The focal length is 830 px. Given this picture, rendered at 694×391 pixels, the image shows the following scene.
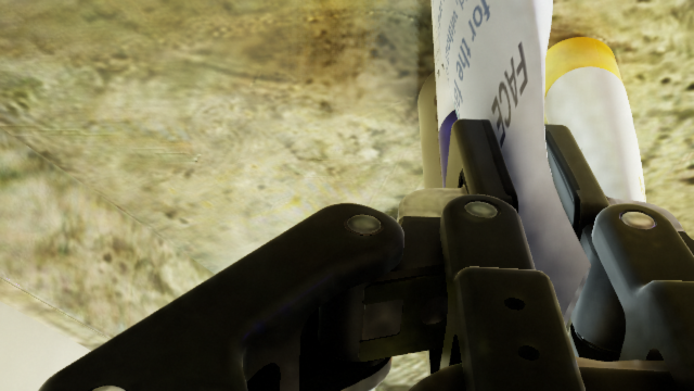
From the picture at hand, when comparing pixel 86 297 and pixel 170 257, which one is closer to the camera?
pixel 86 297

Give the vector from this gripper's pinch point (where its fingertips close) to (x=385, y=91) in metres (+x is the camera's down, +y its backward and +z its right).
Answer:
(-0.043, -0.226, -0.014)

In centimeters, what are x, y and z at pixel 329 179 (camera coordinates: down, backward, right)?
(-0.8, -44.6, -1.0)

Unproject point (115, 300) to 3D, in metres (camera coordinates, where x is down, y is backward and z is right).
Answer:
(0.056, -0.440, -0.123)

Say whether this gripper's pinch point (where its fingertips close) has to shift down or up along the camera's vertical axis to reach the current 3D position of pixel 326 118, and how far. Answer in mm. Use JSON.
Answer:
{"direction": "up", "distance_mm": 32}

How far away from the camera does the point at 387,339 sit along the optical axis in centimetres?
12.4

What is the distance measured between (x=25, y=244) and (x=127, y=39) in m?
0.116

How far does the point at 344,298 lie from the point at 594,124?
0.748 feet

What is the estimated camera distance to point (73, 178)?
0.450m

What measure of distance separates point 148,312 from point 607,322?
36.2 cm

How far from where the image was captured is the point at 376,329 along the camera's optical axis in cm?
12.3

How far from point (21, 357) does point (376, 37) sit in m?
0.231

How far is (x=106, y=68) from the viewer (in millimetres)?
392

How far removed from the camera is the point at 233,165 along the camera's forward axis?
0.440m

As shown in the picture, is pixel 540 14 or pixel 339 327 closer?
pixel 339 327

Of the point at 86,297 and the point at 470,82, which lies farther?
the point at 86,297

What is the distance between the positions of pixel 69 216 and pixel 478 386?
38.7 cm

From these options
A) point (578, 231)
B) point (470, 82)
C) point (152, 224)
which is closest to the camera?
point (578, 231)

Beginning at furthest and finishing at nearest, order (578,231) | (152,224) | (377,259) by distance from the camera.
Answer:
(152,224) > (578,231) > (377,259)

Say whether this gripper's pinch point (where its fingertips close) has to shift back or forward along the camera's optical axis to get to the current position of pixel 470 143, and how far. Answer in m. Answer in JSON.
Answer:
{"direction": "back", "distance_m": 0.018}

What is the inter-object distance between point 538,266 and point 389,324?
0.025 metres

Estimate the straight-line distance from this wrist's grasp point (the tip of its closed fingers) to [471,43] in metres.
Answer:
0.026

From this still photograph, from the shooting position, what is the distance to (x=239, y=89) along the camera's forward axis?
39.9 cm

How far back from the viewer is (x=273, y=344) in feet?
0.339

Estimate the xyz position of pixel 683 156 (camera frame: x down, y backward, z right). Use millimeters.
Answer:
(-20, -424, 173)

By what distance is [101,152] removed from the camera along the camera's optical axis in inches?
17.13

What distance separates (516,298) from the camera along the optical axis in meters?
0.098
